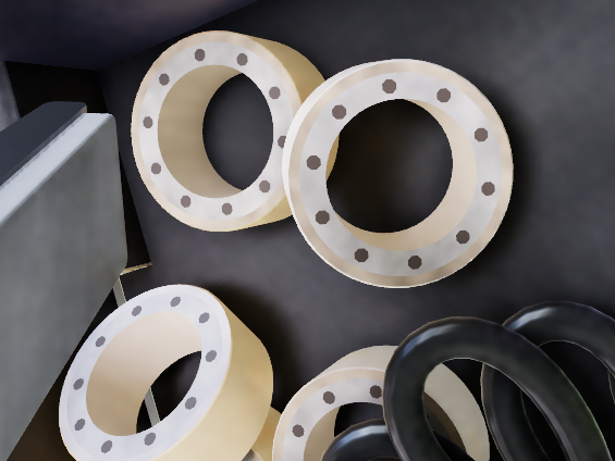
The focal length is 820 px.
Pixel (x=574, y=450) is how far from the beige tape roll seen at (x=451, y=101)?
A: 9.0 inches B: 4.7 inches C: 2.5 inches
C
What's the distance from my viewpoint to the beige tape roll seen at (x=451, y=101)?
A: 5.6 inches B: 9.2 inches
A
How far into the scene is pixel (x=167, y=103), counting from the camera?
A: 67.4 inches B: 6.8 inches C: 14.7 inches D: 31.4 inches
B
Can you measure pixel (x=508, y=381) to pixel (x=165, y=88)?
A: 5.2 inches B: 3.5 inches
B
